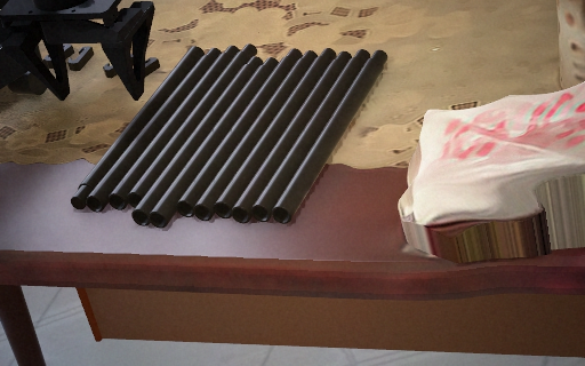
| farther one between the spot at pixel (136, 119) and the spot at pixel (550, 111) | the spot at pixel (136, 119) |
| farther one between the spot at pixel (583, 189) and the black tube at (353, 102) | the black tube at (353, 102) |
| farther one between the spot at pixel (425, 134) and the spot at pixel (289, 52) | the spot at pixel (289, 52) |
